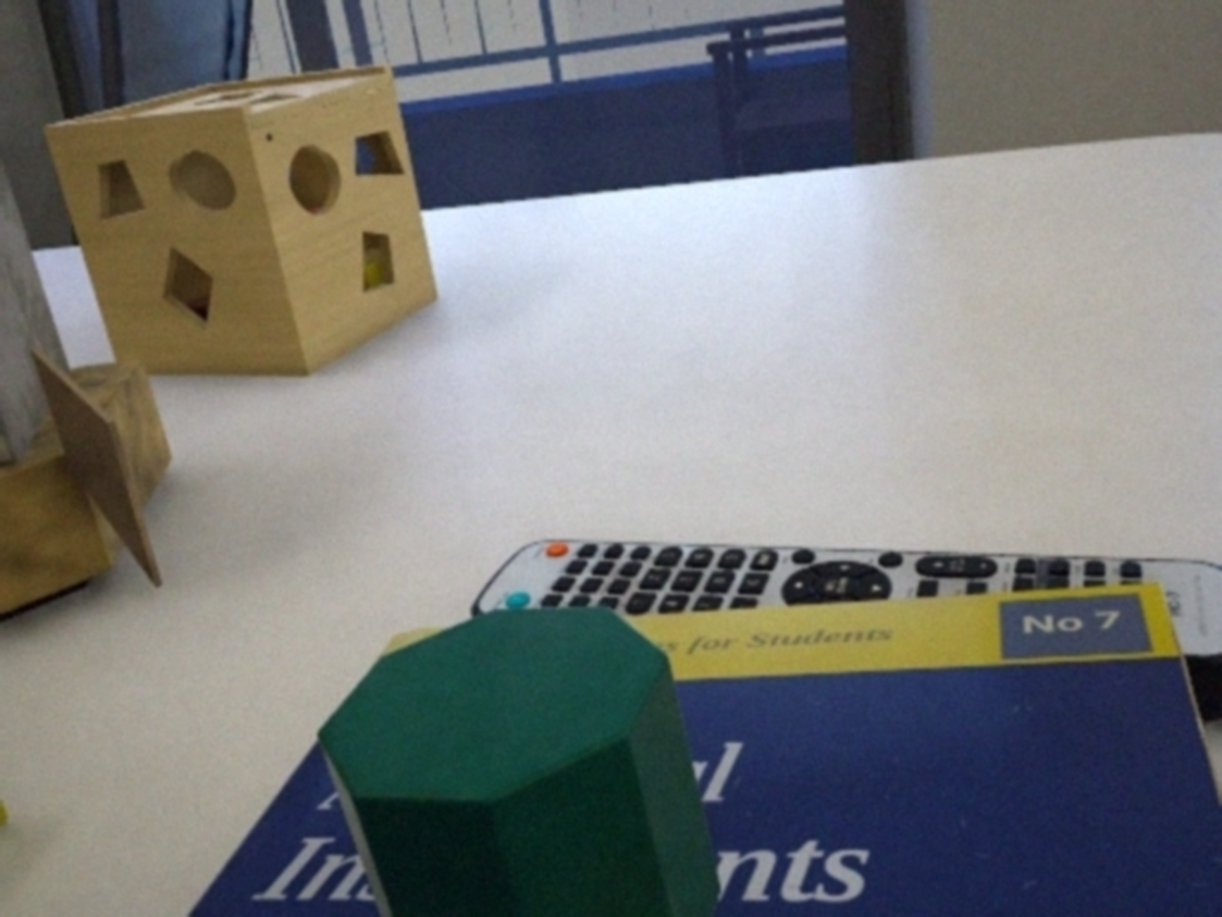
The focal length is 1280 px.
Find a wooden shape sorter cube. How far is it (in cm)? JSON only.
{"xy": [242, 223], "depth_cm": 65.3}
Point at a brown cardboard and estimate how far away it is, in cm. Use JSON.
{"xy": [106, 421], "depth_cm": 43.3}
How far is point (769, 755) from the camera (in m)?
0.238
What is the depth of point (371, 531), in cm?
48.4
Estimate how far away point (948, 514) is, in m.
0.428
